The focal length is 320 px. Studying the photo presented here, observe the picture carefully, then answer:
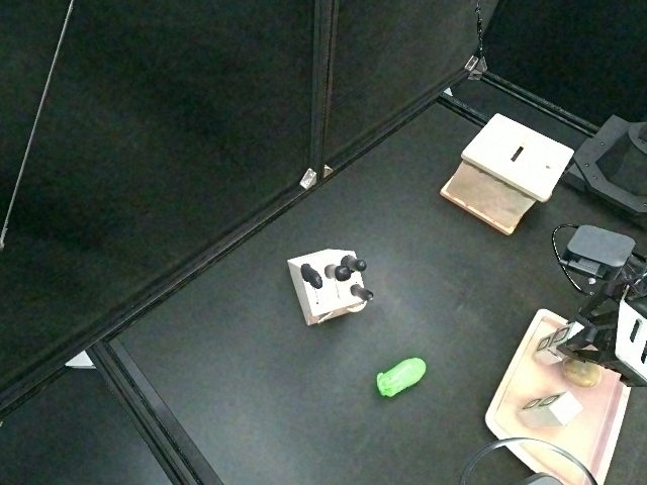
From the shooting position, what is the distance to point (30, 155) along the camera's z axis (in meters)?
0.259

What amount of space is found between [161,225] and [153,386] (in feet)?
0.703

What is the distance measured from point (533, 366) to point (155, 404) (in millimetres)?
530

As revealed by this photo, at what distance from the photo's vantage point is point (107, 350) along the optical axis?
432mm

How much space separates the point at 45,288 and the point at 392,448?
1.475ft

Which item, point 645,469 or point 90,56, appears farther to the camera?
point 645,469

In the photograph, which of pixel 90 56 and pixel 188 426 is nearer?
pixel 90 56

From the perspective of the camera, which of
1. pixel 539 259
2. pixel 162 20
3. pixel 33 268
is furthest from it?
pixel 539 259

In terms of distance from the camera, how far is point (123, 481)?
372 mm

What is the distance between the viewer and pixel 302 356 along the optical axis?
1.495 ft

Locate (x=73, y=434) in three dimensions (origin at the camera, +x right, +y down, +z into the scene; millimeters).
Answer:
(-309, 238, 392)

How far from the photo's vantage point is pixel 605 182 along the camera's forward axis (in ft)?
2.030

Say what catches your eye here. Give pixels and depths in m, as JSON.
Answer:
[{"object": "black handled knife", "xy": [312, 274], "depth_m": 0.334}, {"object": "small white block", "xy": [559, 404], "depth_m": 0.370}, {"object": "green toy vegetable", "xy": [393, 376], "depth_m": 0.422}, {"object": "wooden box", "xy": [525, 168], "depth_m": 0.527}]

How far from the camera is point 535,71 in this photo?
792 mm

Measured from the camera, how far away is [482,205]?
58.7 centimetres

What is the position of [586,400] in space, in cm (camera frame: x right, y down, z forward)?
(36.7, 22.1, 44.3)

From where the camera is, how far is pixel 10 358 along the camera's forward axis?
1.226ft

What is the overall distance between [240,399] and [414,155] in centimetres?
56.8
